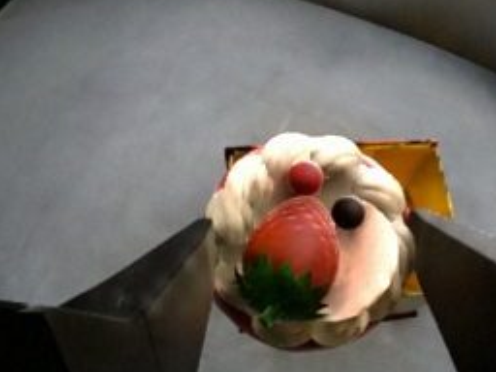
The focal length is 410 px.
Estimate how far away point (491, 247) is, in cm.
7.4
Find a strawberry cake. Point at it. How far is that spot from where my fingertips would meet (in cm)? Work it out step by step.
Where the fingertips would meet: pixel (308, 233), depth ~ 10.9 cm
Strawberry cake: pixel (278, 283), depth ~ 7.8 cm
Ahead = object depth - fingertip depth = 7.8 - 10.9 = -3.1 cm
Right of the fingertips ~ -0.9 cm
Down from the fingertips ~ 0.5 cm
Distance = sqrt(ahead**2 + right**2 + down**2) = sqrt((-3.1)**2 + (-0.9)**2 + 0.5**2) = 3.3 cm
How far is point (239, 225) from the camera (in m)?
0.10
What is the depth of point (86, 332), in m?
0.04
